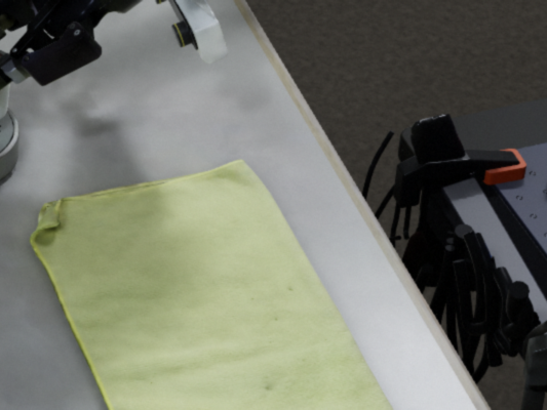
**How far away from the viewer does the surface at [403, 318] sit?
A. 3.33 meters B. 1.85 meters**
B

**Which is further off, the surface at [450, 10] or the surface at [540, 258]?
A. the surface at [540, 258] B. the surface at [450, 10]**
B

**In this picture, how far from the camera is the surface at [33, 244]?
A. 3.49 meters B. 1.88 meters C. 1.01 meters**
B

**Along the viewing direction, how far away is the surface at [352, 168]?
A. 3.20 meters B. 6.27 meters**
A

**The surface at [326, 330] to the surface at [403, 318], how far?
A. 0.07 meters B. 0.04 meters**
A

**distance from camera to the surface at [10, 284]?
A. 7.66 meters B. 1.85 meters C. 4.77 meters D. 2.97 meters**
B

**depth from camera for the surface at [326, 330]
A. 5.96 meters B. 4.01 meters C. 2.70 meters D. 1.82 meters**
D

**What's the spatial distance between the surface at [10, 284] and the surface at [352, 168]?
A. 1.39 meters B. 2.21 meters C. 3.53 meters D. 5.63 meters**
A

